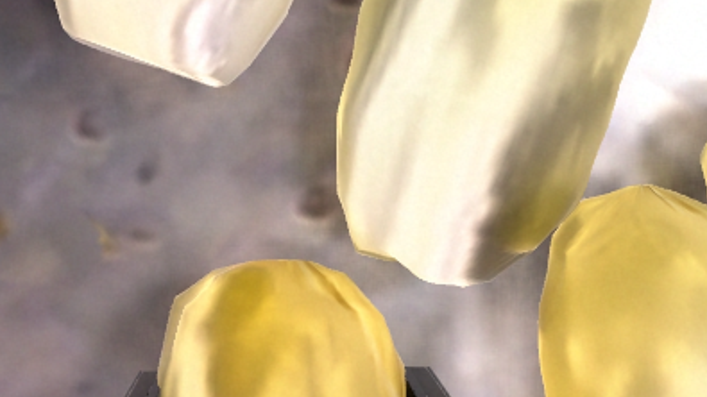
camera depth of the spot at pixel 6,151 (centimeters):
16.7
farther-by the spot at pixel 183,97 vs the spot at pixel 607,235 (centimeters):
2.3
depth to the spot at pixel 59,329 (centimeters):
17.0
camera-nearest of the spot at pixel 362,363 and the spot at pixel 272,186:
spot at pixel 362,363
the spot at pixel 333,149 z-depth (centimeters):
17.4
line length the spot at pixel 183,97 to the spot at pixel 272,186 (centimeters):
2.8
